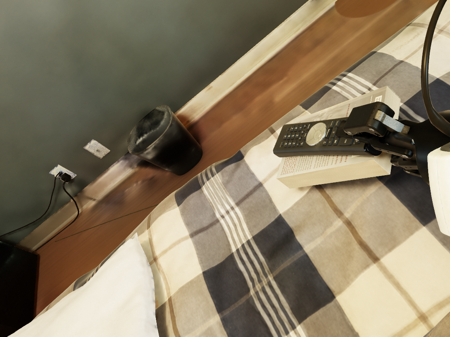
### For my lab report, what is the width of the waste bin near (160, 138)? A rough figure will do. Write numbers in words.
Twenty-three centimetres.

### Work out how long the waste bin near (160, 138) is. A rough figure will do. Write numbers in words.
Thirty-two centimetres.

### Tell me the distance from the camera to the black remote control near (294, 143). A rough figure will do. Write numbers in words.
Fifty-three centimetres.

